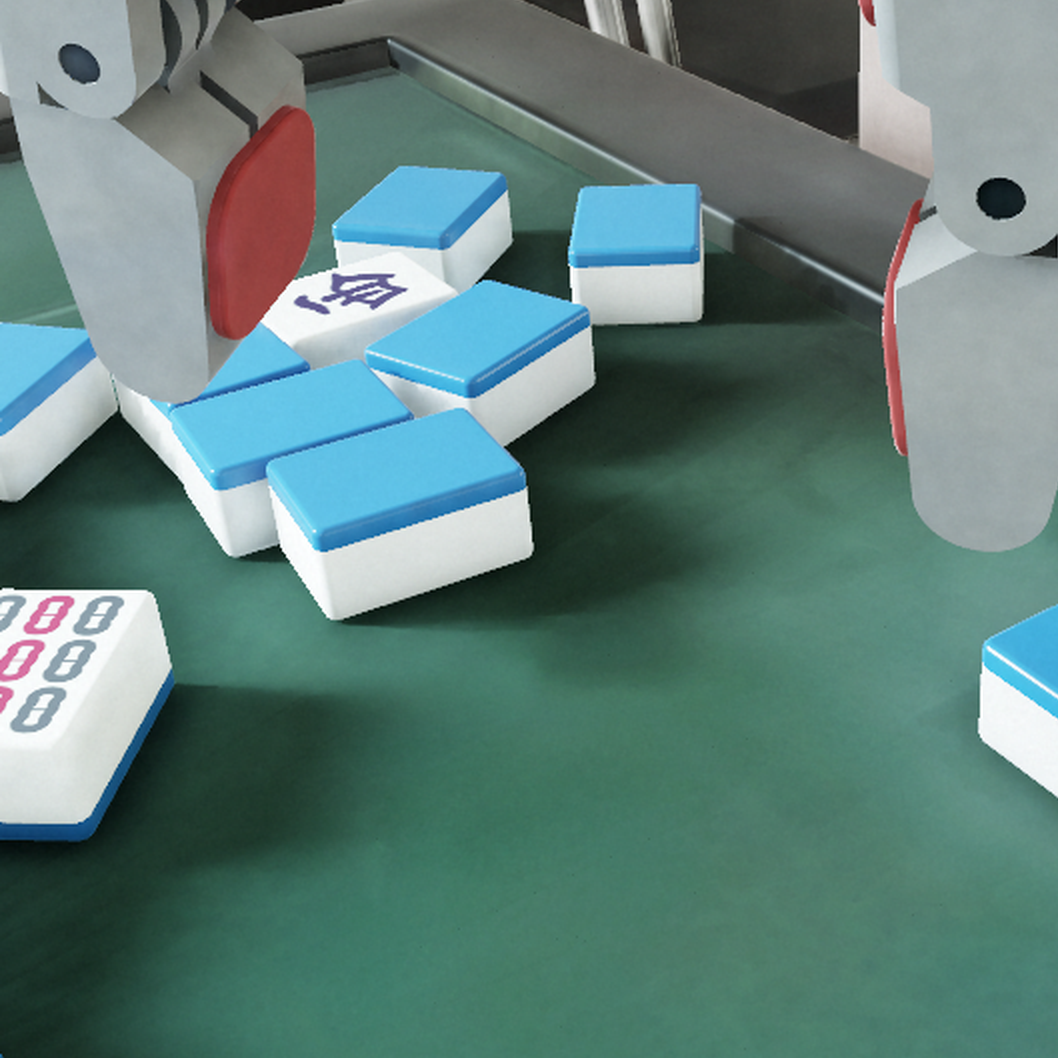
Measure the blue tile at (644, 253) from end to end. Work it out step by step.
True size ≈ 3.5 cm
Opposite edges: (570, 256), (703, 252)
Size in pixels = √((703 - 570)² + (256 - 252)²) = 133 px
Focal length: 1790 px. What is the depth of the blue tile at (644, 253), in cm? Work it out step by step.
Depth = focal length · true size / size in pixels = 1790 · 3.5 / 133 = 47.1 cm
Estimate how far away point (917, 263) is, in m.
0.227
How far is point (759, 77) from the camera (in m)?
1.544
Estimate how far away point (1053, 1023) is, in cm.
26.8
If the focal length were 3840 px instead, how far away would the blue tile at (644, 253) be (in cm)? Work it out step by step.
Depth = focal length · true size / size in pixels = 3840 · 3.5 / 133 = 101.1 cm
